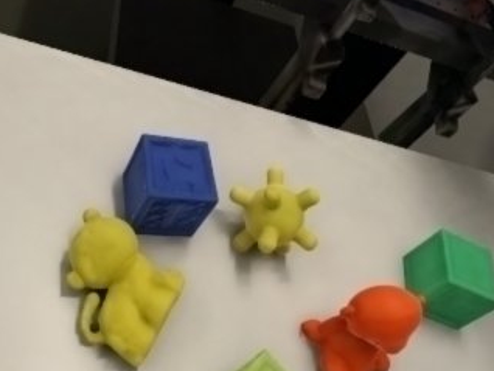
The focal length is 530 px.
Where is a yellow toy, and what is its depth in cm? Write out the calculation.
Position in the image: (134, 277)
Edges: (71, 263), (169, 314)
Size in the image = sqrt((169 - 71)^2 + (314 - 263)^2) = 110 px
Real size: about 7.0 cm
Depth = focal length * real size / size in the image = 530 * 7.0 / 110 = 33.7 cm
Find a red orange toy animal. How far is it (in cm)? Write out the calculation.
Position in the image: (342, 351)
Edges: (321, 359), (425, 303)
Size in the image = sqrt((425 - 321)^2 + (359 - 303)^2) = 118 px
Real size: about 8.4 cm
Depth = focal length * real size / size in the image = 530 * 8.4 / 118 = 37.7 cm
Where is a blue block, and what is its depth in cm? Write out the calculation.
Position in the image: (182, 182)
Edges: (168, 235), (173, 138)
Size in the image = sqrt((173 - 168)^2 + (235 - 138)^2) = 97 px
Real size: about 7.4 cm
Depth = focal length * real size / size in the image = 530 * 7.4 / 97 = 40.4 cm
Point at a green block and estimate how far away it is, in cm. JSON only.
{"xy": [449, 270], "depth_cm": 43.2}
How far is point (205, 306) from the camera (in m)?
0.384
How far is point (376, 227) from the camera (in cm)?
51.1
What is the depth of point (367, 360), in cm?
38.4
